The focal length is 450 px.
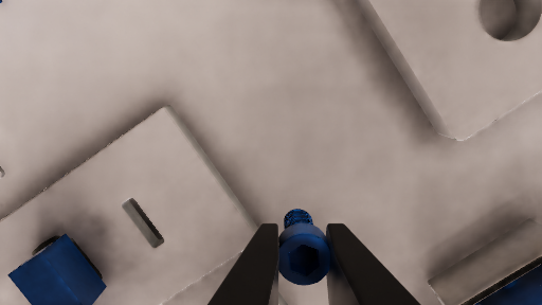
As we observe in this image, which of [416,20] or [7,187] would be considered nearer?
[416,20]

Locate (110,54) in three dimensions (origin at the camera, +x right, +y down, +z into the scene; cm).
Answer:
(-5.0, -3.0, 14.0)

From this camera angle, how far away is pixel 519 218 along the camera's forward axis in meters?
0.148

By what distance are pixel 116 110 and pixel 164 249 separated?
4.6 centimetres

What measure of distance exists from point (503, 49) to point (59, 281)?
0.139 m

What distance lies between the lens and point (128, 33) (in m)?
0.139

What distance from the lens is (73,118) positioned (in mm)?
143

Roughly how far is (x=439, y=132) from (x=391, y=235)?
0.037 meters

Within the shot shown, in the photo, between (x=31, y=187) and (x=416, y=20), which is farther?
(x=31, y=187)

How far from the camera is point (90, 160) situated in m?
0.137

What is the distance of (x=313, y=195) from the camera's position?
0.147 m

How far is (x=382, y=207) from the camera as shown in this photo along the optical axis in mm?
147

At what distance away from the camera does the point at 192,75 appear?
0.141m

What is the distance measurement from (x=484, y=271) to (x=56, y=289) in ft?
0.411

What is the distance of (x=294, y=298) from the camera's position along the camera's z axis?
15.3cm

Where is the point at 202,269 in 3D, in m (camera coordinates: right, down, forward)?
(-0.021, 0.037, 0.142)

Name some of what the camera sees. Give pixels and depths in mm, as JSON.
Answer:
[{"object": "blue block", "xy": [53, 280], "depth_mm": 126}, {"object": "small blue cylinder", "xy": [304, 269], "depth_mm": 107}]
